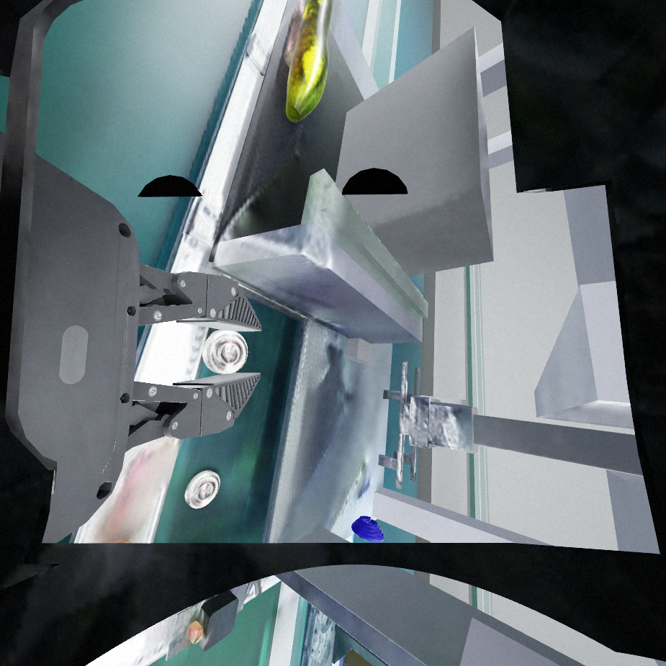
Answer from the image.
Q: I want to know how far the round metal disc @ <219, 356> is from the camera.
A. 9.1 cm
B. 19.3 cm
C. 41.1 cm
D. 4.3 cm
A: B
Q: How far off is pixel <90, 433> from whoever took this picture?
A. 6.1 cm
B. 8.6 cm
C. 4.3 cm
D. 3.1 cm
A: A
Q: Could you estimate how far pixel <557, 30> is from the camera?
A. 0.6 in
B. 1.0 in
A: A
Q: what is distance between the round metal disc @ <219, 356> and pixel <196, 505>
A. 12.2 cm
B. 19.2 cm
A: B
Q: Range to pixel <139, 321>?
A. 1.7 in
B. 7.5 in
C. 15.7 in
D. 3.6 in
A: D
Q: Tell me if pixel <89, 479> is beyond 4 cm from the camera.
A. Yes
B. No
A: A
